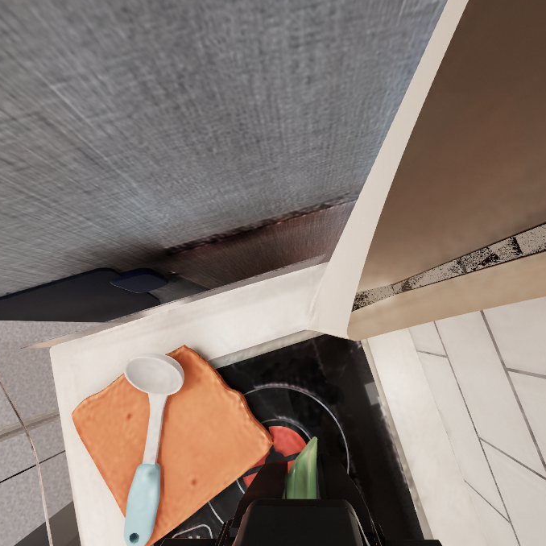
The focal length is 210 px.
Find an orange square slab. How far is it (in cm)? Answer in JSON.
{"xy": [222, 420], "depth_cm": 15.2}
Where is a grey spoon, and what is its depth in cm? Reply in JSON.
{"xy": [146, 493], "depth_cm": 14.0}
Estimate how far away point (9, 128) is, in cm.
9.6
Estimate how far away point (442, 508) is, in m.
0.16
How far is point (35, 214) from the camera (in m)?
0.14
